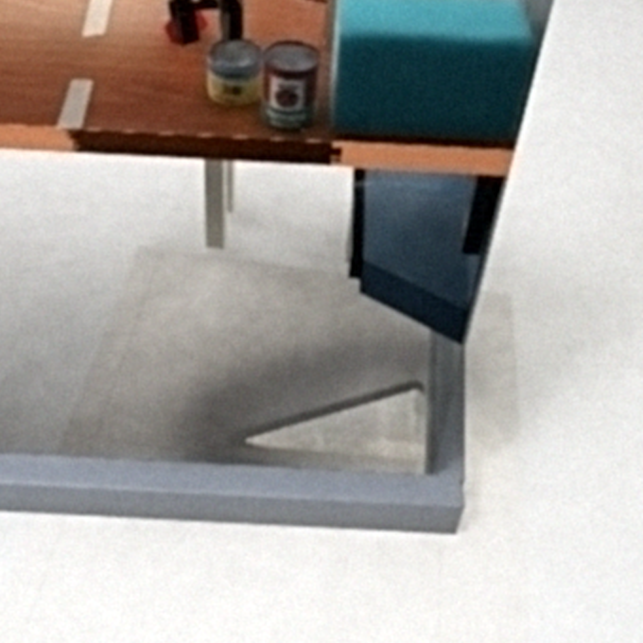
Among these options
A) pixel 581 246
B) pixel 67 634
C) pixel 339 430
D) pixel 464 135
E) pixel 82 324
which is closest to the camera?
pixel 464 135

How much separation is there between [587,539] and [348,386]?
0.482 m

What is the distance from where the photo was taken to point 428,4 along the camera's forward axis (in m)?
0.991

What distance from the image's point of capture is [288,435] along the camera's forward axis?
1.672 m

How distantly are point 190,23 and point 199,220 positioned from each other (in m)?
1.048

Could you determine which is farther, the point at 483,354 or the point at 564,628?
the point at 483,354

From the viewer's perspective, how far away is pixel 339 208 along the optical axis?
2100 mm

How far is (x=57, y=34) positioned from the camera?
1.158 m

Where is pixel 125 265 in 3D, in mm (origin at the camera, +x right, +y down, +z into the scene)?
(-413, -118, 1931)

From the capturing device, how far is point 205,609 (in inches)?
57.06

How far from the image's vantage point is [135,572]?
1481 millimetres

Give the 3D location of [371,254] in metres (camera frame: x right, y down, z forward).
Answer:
(0.073, -0.099, 1.354)

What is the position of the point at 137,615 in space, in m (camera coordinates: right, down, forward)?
(-0.278, 0.439, 1.435)

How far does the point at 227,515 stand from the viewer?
5.008 ft

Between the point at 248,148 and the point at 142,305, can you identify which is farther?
the point at 142,305

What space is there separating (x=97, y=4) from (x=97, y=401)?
2.476ft

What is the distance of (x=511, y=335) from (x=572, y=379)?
144 millimetres

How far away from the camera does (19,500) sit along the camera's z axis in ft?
4.925

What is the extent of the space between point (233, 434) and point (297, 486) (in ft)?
0.703

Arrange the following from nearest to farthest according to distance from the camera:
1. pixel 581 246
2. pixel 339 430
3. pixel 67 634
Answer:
1. pixel 67 634
2. pixel 339 430
3. pixel 581 246

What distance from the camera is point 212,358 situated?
1779 mm

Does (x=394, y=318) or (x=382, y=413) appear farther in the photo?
(x=394, y=318)

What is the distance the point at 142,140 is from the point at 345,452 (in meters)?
0.772
